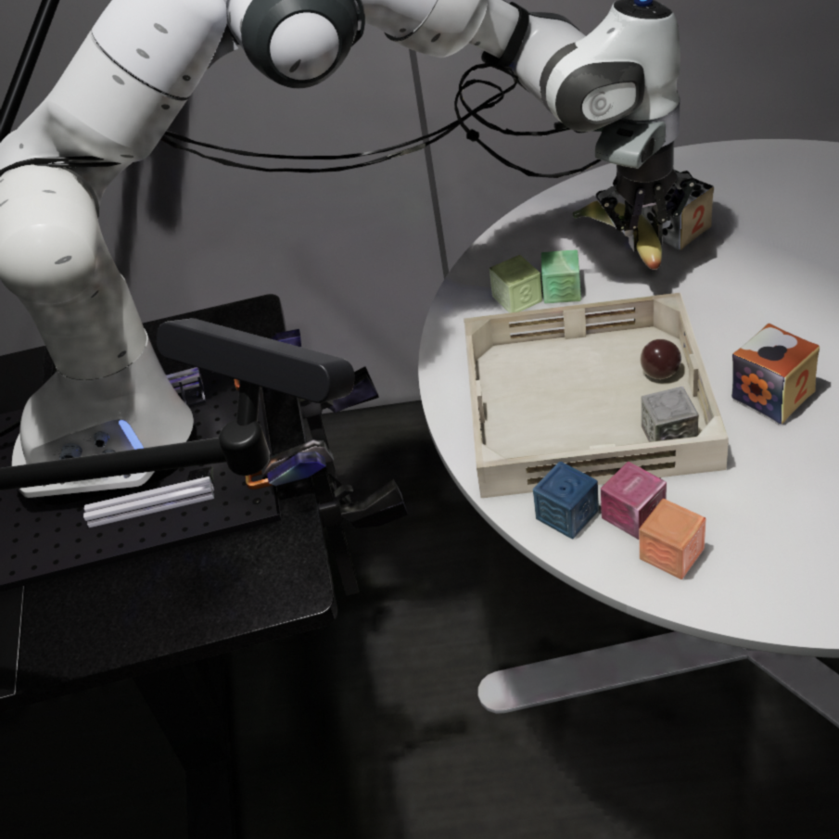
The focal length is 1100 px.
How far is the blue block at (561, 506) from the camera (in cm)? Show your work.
Real size ≈ 7.5 cm
Endpoints: (550, 527), (581, 471)
Size in pixels = √((581 − 550)² + (527 − 471)²) = 64 px
Distance = focal length × real size / size in pixels = 1100 × 7.5 / 64 = 128.9 cm
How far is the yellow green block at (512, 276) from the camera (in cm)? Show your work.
Real size ≈ 7.5 cm
Endpoints: (505, 260), (526, 308)
Size in pixels = √((526 − 505)² + (308 − 260)²) = 52 px
Distance = focal length × real size / size in pixels = 1100 × 7.5 / 52 = 158.7 cm
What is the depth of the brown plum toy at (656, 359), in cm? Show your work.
Real size ≈ 5.3 cm
Endpoints: (639, 359), (681, 359)
Size in pixels = 681 − 639 = 42 px
Distance = focal length × real size / size in pixels = 1100 × 5.3 / 42 = 138.8 cm
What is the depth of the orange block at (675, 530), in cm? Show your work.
Real size ≈ 7.3 cm
Endpoints: (657, 567), (686, 509)
Size in pixels = √((686 − 657)² + (567 − 509)²) = 65 px
Distance = focal length × real size / size in pixels = 1100 × 7.3 / 65 = 123.5 cm
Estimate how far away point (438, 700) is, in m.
1.94
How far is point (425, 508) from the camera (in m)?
2.27
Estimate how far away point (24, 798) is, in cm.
187.9
